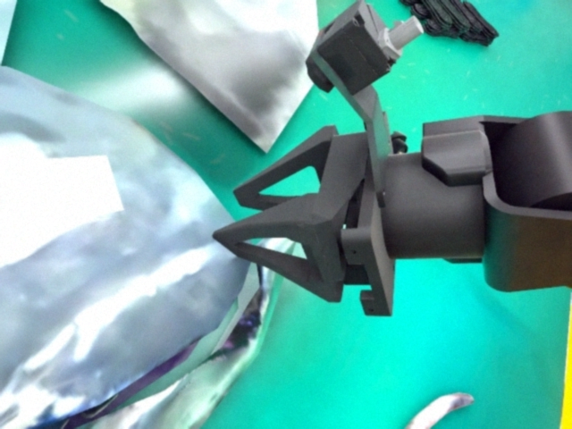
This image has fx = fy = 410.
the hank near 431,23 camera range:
76.3 cm
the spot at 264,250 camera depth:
24.4 cm
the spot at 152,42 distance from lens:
38.4 cm
